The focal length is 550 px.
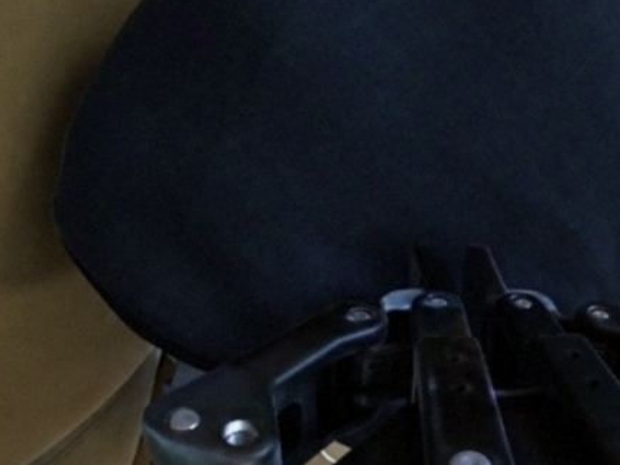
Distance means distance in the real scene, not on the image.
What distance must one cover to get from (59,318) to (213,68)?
17.2cm

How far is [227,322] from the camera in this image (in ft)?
0.595

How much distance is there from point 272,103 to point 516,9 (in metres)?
0.082

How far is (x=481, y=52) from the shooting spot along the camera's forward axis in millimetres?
159

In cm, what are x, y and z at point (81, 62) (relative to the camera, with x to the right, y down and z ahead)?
(-9.2, -6.4, 20.0)

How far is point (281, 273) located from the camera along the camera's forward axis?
0.573ft

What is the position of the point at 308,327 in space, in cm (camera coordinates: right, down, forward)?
(0.0, 1.9, 11.3)

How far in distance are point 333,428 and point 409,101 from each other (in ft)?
0.322

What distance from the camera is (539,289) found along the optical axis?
180 millimetres

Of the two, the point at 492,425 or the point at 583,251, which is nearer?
the point at 492,425

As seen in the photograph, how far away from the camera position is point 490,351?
0.127m

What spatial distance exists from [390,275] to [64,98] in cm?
14.3

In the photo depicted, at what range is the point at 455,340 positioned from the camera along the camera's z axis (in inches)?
3.87

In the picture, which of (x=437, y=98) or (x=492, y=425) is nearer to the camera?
(x=492, y=425)

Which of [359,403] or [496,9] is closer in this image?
[359,403]

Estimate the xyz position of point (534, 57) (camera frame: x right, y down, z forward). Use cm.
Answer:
(7.0, -5.5, 15.8)

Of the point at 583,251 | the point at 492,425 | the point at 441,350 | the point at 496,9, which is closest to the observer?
the point at 492,425

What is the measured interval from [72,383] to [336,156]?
0.788 feet

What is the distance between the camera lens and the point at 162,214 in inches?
6.85

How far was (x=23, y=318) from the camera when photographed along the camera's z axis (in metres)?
0.243

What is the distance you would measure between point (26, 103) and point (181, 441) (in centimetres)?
16.0

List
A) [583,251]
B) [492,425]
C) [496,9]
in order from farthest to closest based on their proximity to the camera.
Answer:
[583,251] → [496,9] → [492,425]

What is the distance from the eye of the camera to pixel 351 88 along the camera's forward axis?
0.159 metres
